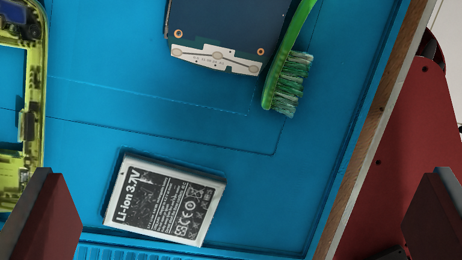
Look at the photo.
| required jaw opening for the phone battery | 5.5 centimetres. |
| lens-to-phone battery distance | 21.2 centimetres. |
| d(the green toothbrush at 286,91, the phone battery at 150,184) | 8.5 centimetres. |
